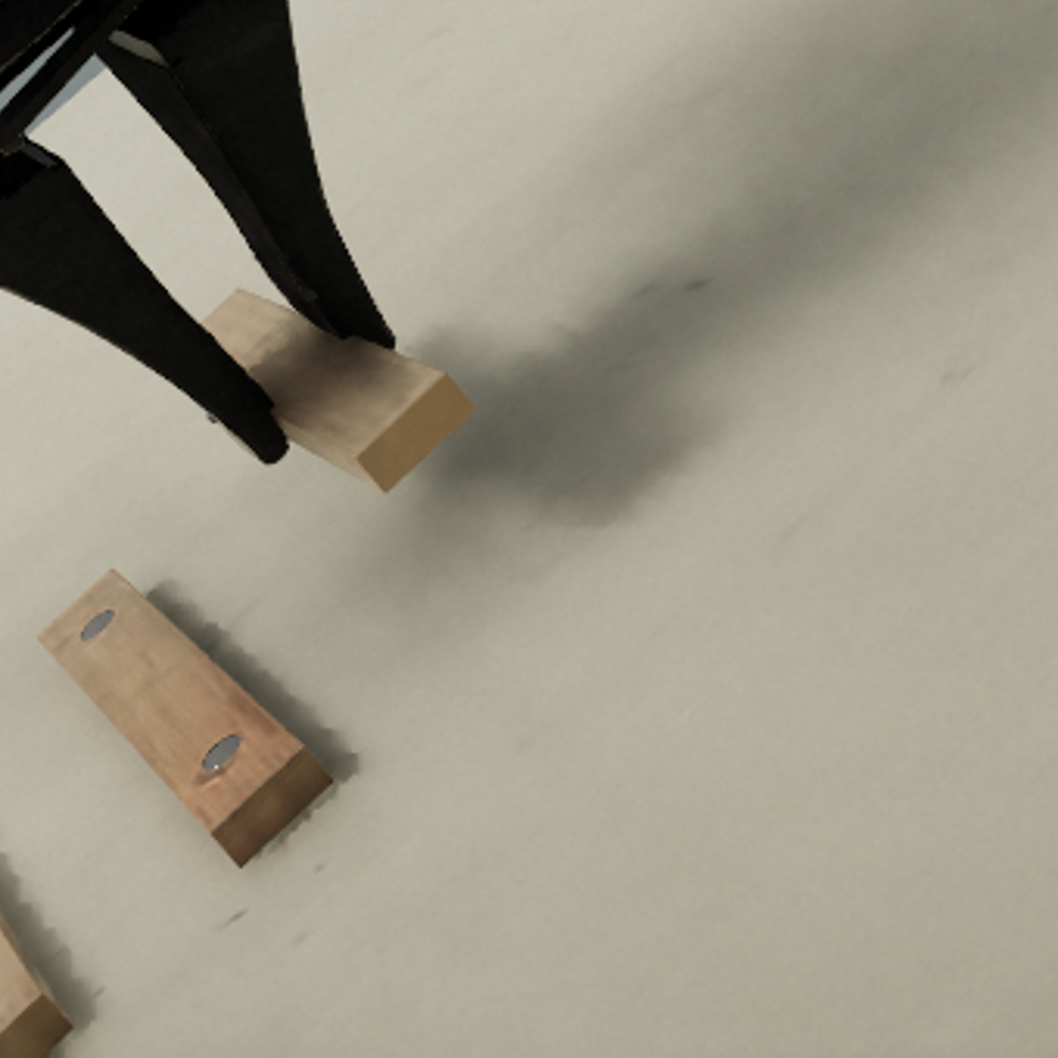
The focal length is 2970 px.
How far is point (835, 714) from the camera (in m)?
0.346
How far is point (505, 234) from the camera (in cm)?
54.3
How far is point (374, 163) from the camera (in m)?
0.627
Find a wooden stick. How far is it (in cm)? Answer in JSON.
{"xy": [160, 711], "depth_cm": 45.2}
